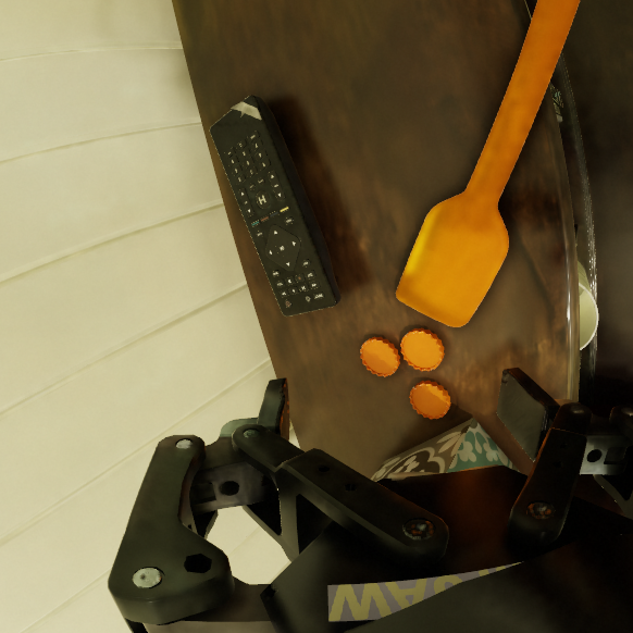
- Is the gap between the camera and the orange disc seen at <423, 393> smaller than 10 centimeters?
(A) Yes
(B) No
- (B) No
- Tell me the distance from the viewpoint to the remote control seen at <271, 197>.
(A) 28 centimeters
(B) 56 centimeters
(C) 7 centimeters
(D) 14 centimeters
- (A) 28 centimeters
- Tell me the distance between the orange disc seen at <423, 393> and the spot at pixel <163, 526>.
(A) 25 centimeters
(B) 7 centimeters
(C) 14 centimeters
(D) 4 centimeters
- (A) 25 centimeters
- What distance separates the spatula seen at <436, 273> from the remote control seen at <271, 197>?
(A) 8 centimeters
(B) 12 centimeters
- (B) 12 centimeters
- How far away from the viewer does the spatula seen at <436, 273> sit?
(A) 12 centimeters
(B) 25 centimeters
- (B) 25 centimeters
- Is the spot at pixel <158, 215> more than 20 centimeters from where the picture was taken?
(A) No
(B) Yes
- (B) Yes
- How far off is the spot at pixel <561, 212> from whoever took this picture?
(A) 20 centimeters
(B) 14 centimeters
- (A) 20 centimeters
